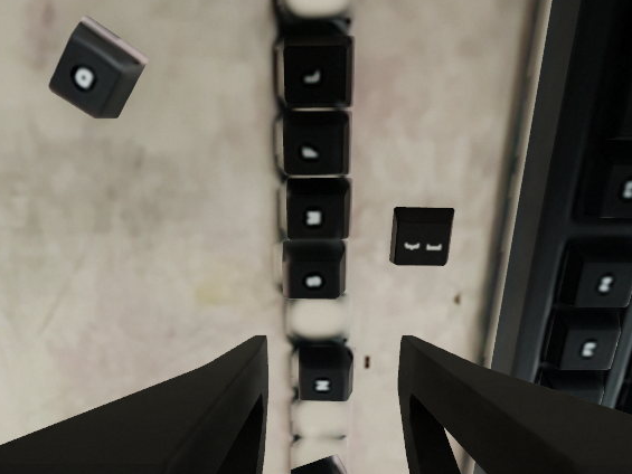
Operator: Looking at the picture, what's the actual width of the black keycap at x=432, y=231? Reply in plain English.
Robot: 1.6 cm
